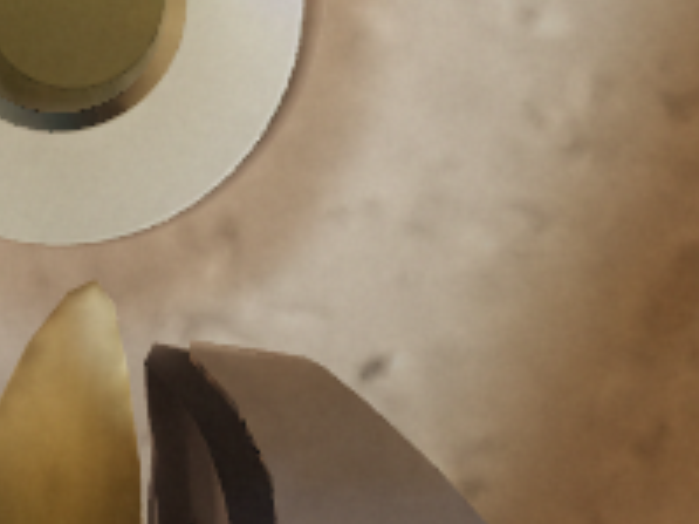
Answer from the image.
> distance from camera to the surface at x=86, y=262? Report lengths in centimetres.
It's about 16.6 cm away.
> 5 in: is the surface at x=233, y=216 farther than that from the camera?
yes
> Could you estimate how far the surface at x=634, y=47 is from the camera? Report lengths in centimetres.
I'd say 17.0 cm.
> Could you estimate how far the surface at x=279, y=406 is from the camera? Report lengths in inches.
That's 3.6 in.
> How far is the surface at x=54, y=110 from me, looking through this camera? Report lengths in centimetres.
Depth: 17.0 cm.
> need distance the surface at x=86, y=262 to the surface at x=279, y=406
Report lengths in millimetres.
I get 79 mm.
